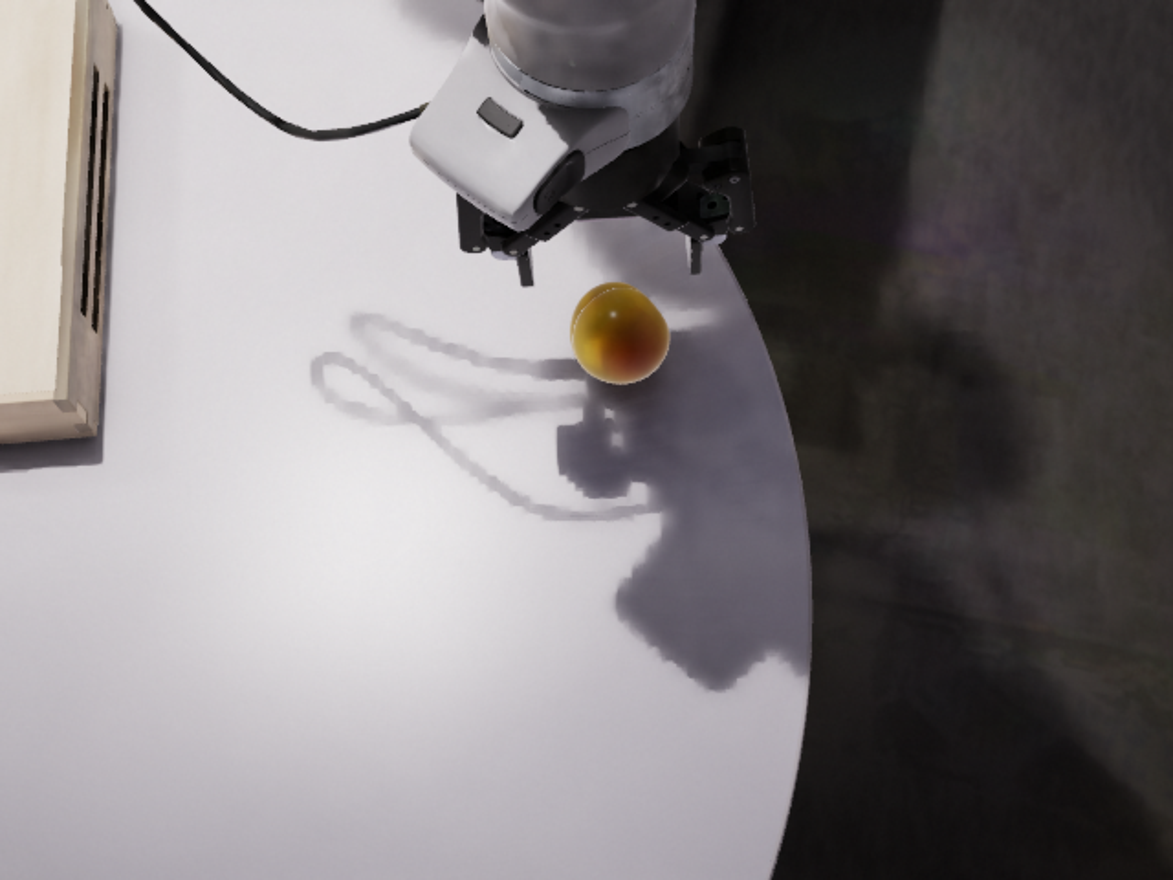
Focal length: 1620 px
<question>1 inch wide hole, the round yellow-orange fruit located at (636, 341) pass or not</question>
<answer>no</answer>
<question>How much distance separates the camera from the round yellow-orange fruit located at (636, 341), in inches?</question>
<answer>roughly 36.3 inches</answer>
